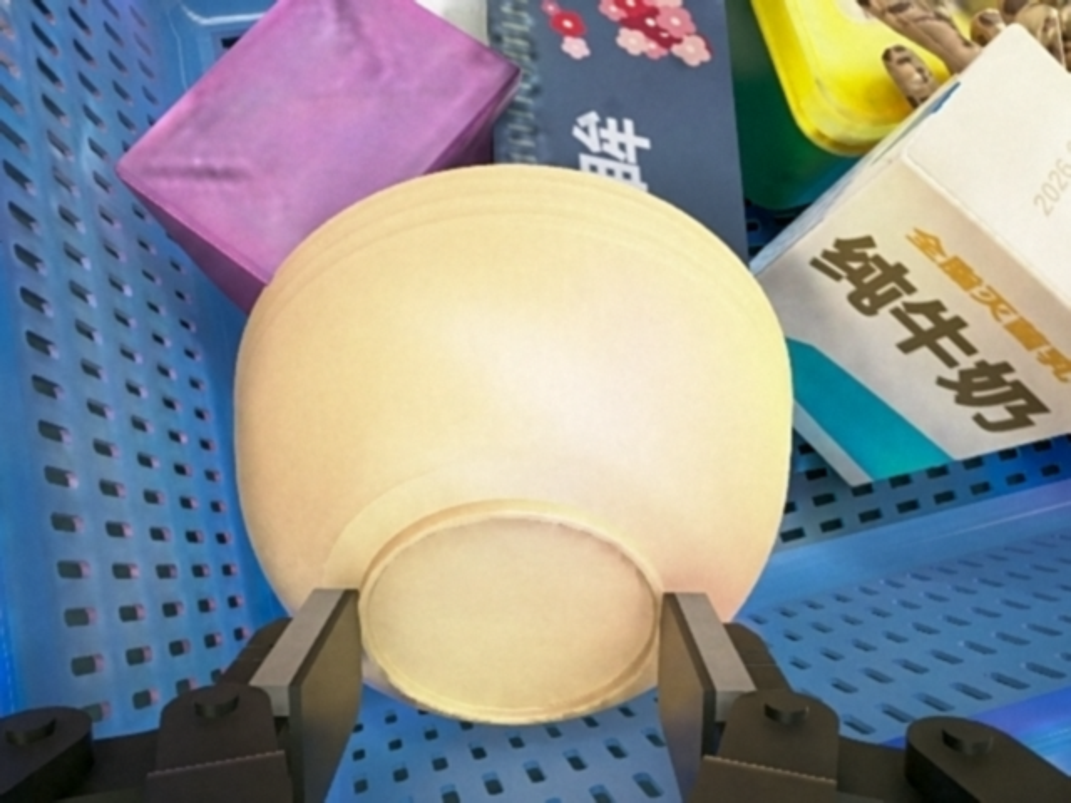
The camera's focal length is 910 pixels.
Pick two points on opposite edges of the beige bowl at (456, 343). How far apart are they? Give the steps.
True span: about 10.0 cm
Edge pixels: (513, 163), (513, 724)
Apparent span = 724 - 163 = 561 px
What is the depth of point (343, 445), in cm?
14.2
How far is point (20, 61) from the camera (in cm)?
16.1
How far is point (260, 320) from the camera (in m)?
0.171
